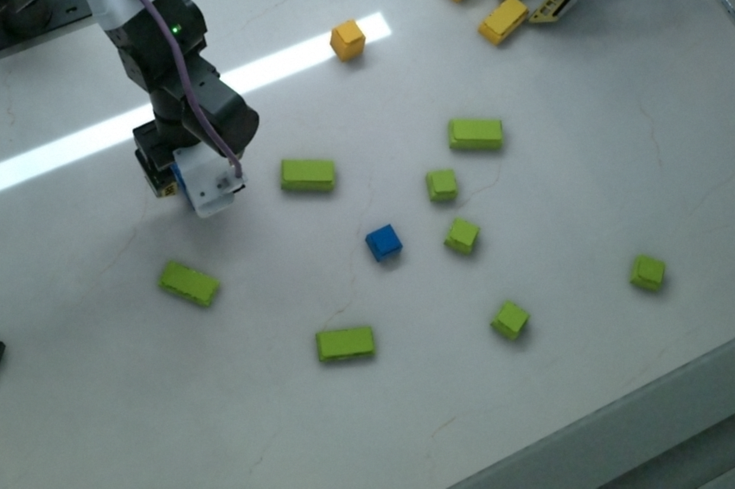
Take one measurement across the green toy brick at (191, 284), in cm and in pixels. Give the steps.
Real size ~ 6.3 cm
Edges: (163, 272), (214, 294)
Apparent size = sqrt((214 - 163)**2 + (294 - 272)**2) = 56 px
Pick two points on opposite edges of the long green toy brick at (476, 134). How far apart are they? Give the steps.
Real size ~ 6.6 cm
Edges: (447, 134), (502, 134)
Apparent size = 502 - 447 = 55 px
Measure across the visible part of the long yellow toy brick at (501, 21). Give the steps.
Real size ~ 6.5 cm
Edges: (486, 37), (521, 2)
Apparent size = sqrt((521 - 486)**2 + (37 - 2)**2) = 49 px
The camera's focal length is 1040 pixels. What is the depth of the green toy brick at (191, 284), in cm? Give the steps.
Distance = focal length * real size / apparent size = 1040 * 6.3 / 56 = 117.0 cm
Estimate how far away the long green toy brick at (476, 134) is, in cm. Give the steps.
Distance = focal length * real size / apparent size = 1040 * 6.6 / 55 = 124.8 cm
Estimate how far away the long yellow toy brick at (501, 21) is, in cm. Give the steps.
Distance = focal length * real size / apparent size = 1040 * 6.5 / 49 = 138.0 cm
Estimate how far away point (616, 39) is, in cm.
136.7
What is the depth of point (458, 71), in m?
1.333
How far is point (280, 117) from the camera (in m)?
1.292
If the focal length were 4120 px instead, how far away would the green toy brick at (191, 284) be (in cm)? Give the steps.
Distance = focal length * real size / apparent size = 4120 * 6.3 / 56 = 463.5 cm
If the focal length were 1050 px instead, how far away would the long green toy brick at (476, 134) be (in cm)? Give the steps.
Distance = focal length * real size / apparent size = 1050 * 6.6 / 55 = 126.0 cm
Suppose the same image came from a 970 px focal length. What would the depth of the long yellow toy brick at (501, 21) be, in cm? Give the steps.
Distance = focal length * real size / apparent size = 970 * 6.5 / 49 = 128.7 cm
